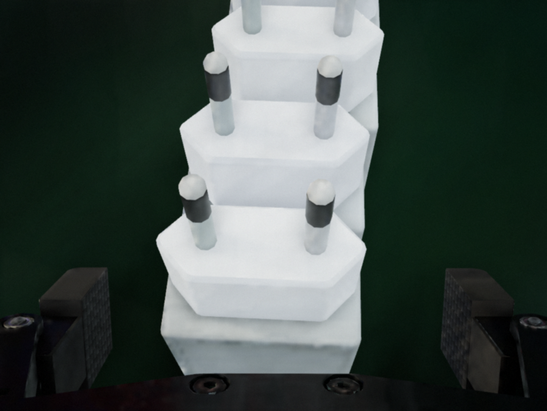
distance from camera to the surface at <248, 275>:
100 mm.
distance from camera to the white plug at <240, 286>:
101 mm.
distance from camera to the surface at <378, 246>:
176 mm.
